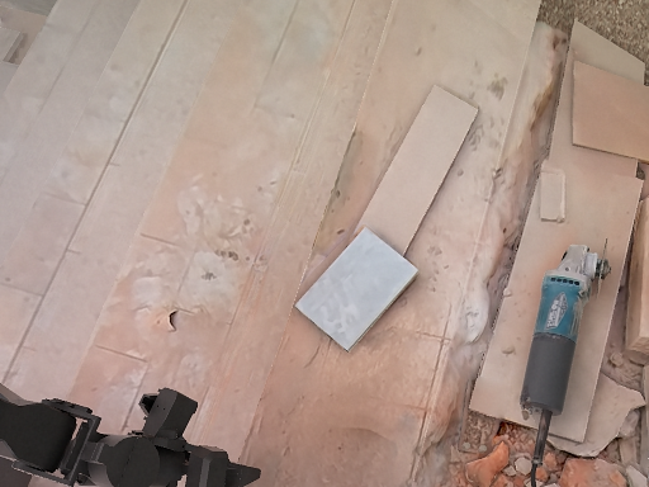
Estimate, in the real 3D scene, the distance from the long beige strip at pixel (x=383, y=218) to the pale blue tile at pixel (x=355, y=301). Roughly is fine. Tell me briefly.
Roughly 14 cm.

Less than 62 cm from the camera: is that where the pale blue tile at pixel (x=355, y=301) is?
No

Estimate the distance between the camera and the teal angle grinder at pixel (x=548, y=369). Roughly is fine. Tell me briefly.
Roughly 110 cm from the viewpoint.

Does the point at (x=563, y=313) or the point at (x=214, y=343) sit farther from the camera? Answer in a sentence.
The point at (x=214, y=343) lies farther out.

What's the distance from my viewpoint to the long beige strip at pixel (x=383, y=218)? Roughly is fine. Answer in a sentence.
It's about 121 cm away.

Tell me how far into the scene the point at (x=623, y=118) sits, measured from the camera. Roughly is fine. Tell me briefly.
132 cm.

